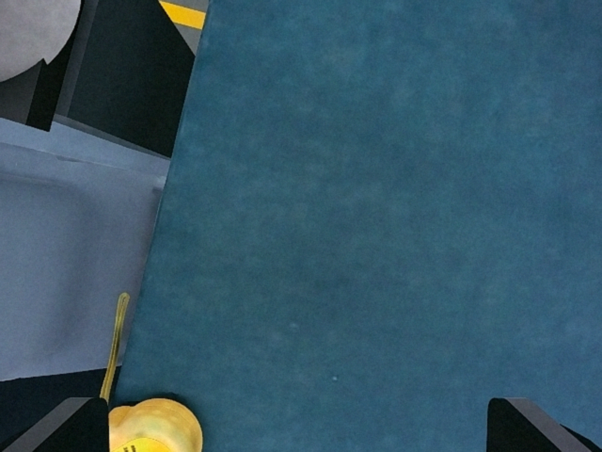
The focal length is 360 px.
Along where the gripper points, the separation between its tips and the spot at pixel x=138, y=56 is 27cm.
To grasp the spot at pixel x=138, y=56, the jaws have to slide left.
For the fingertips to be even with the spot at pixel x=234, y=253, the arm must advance 19cm.
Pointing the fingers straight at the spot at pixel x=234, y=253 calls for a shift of 5cm left and 1cm up.
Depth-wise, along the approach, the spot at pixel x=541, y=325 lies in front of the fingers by 20cm.
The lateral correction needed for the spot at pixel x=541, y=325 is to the right.
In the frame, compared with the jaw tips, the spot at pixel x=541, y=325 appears higher.
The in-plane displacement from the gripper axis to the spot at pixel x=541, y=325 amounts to 19cm right and 4cm down.
